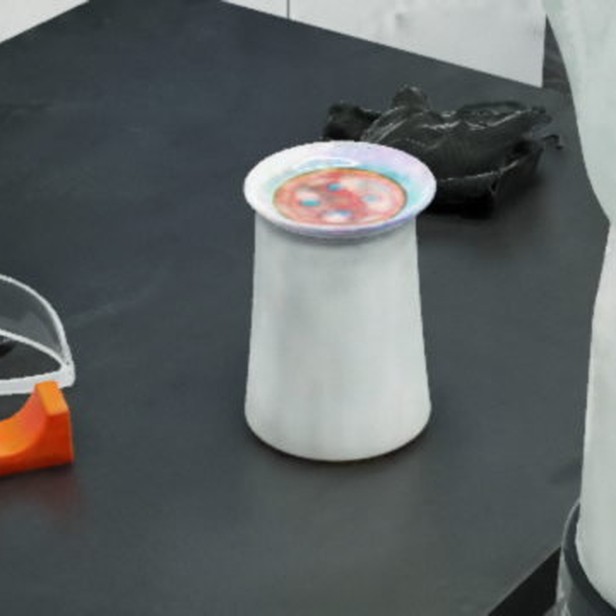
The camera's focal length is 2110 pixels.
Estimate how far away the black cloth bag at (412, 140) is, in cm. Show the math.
Real size ~ 13.2 cm
Edge pixels: (324, 126), (538, 162)
Apparent size = sqrt((538 - 324)**2 + (162 - 126)**2) = 217 px
Depth = focal length * real size / apparent size = 2110 * 13.2 / 217 = 128.4 cm
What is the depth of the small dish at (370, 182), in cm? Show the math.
Real size ~ 8.8 cm
Edge pixels: (244, 189), (435, 189)
Apparent size = 435 - 244 = 191 px
Depth = focal length * real size / apparent size = 2110 * 8.8 / 191 = 97.2 cm
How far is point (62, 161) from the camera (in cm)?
128.0
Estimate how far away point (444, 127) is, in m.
1.235
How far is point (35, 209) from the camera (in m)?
1.227
